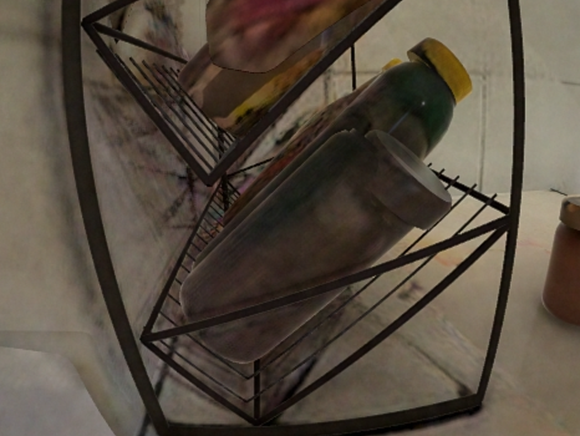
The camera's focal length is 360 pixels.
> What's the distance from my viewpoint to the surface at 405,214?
~0.16 meters.
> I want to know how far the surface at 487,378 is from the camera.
~0.16 meters.
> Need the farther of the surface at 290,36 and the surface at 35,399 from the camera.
The surface at 290,36.
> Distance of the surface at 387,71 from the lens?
~0.24 meters.
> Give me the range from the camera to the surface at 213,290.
~0.19 meters.
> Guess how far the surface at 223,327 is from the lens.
~0.18 meters.
